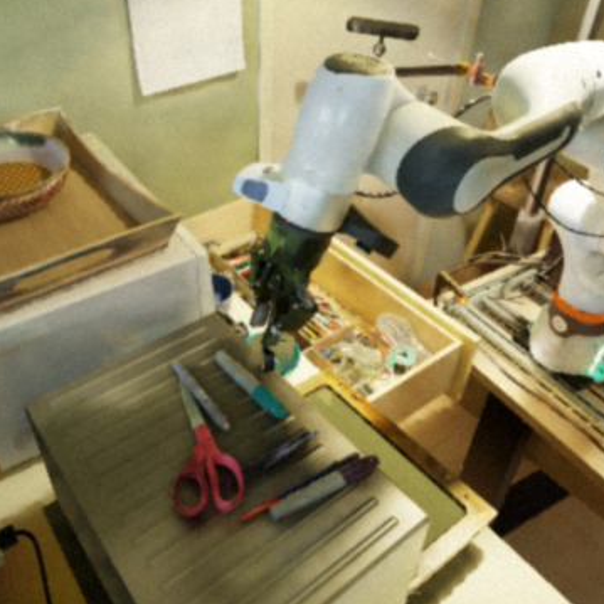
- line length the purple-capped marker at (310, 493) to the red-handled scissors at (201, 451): 133 millimeters.
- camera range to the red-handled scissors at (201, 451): 702 millimeters.
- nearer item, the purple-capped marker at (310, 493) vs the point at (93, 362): The purple-capped marker at (310, 493).
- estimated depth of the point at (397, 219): 2477 millimeters.
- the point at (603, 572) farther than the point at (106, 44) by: 645 millimeters.
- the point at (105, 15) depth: 1235 millimeters.
